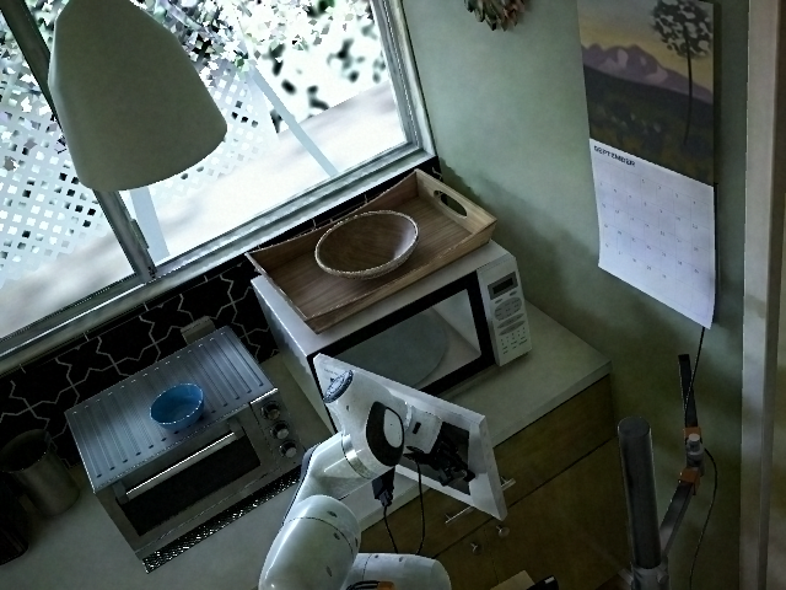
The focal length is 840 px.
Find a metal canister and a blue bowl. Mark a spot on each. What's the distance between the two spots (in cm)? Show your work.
Metal canister: at (48, 479), depth ≈ 194.5 cm
Blue bowl: at (166, 413), depth ≈ 179.3 cm
Gap across the image ≈ 36.0 cm
Depth gap = 194.5 - 179.3 = 15.2 cm
Straight-line distance = √(gap across the image² + depth gap²) = √(36.0² + 15.2²) = 39.1 cm
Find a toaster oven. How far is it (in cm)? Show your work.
Pixel: (198, 495)
Opposite edges: (97, 498), (277, 389)
Apparent size = √((277 - 97)² + (498 - 389)²) = 210 px
Actual size ≈ 41.5 cm
Distance = focal length · actual size / apparent size = 840 · 41.5 / 210 = 166.0 cm
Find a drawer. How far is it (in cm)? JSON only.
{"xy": [532, 445], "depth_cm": 197.2}
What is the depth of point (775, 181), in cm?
125.2
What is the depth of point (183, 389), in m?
1.81
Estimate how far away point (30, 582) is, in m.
1.86
